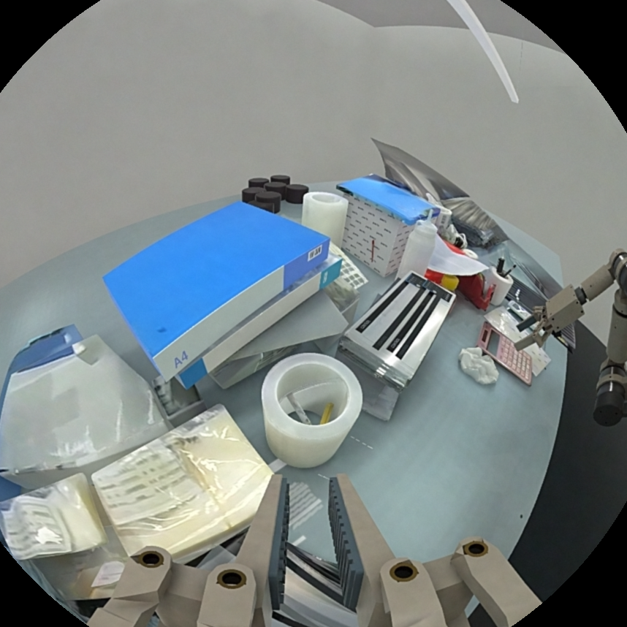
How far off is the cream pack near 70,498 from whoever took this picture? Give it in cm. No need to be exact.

Roughly 13cm.

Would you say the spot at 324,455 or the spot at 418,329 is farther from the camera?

The spot at 418,329 is deeper.

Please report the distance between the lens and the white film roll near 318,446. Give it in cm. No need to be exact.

It's roughly 25cm from the lens.

